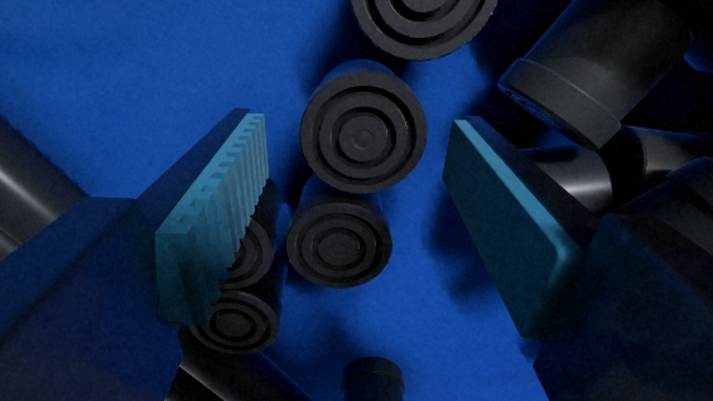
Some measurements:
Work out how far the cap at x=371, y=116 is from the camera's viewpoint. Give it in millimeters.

Approx. 88 millimetres.

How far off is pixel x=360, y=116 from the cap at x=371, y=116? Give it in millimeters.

Approx. 3 millimetres.

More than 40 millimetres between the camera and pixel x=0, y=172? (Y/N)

Y.

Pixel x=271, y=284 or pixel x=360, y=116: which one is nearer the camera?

Pixel x=360, y=116.

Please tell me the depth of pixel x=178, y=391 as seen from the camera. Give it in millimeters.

Approx. 158 millimetres.

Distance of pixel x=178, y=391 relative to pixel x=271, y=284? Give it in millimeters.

Approx. 76 millimetres.

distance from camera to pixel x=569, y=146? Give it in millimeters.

Approx. 113 millimetres.

